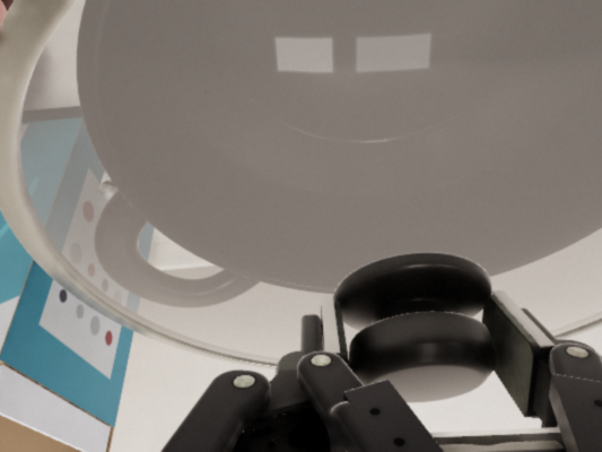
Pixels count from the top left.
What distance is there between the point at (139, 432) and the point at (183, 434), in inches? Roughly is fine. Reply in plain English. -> The distance from the point at (139, 432) to the point at (183, 434) is 17 inches.
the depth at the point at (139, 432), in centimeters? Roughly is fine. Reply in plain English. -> The estimated depth of the point at (139, 432) from the camera is 48 centimeters.
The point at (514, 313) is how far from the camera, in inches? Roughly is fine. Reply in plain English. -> The range from the camera to the point at (514, 313) is 6 inches.
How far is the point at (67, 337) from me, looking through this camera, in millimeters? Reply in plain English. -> In this image, the depth of the point at (67, 337) is roughly 285 millimeters.
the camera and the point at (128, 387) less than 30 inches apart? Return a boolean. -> True
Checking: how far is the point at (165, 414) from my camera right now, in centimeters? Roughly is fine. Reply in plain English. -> In this image, the depth of the point at (165, 414) is roughly 48 centimeters.
